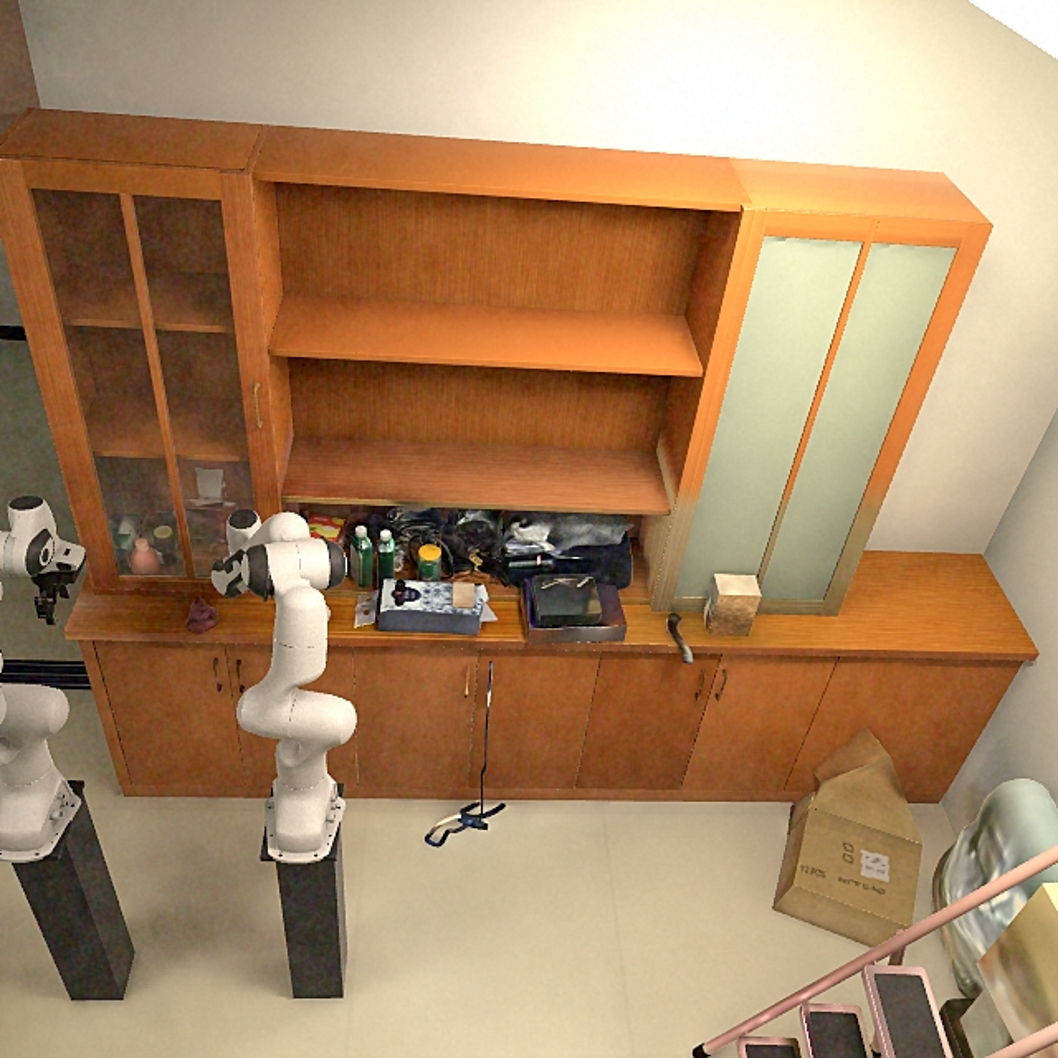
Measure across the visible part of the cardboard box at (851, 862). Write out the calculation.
Real size ≈ 62.6 cm
Endpoints: (838, 935), (874, 737)
Size in pixels = √((874 - 838)² + (935 - 737)²) = 201 px
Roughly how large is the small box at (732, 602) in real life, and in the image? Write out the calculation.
Real size ≈ 18.1 cm
Endpoints: (730, 634), (734, 575)
Size in pixels = √((734 - 730)² + (634 - 575)²) = 59 px
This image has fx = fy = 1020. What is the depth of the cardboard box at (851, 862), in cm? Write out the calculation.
Distance from the camera = focal length · real size / size in pixels = 1020 · 62.6 / 201 = 317.7 cm
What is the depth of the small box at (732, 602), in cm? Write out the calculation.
Distance from the camera = focal length · real size / size in pixels = 1020 · 18.1 / 59 = 312.9 cm
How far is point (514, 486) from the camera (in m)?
2.84
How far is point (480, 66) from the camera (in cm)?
231.8
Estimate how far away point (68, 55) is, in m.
2.26
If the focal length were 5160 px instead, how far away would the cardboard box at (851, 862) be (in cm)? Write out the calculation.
Distance from the camera = focal length · real size / size in pixels = 5160 · 62.6 / 201 = 1607.0 cm
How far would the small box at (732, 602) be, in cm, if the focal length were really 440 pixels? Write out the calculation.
Distance from the camera = focal length · real size / size in pixels = 440 · 18.1 / 59 = 135.0 cm
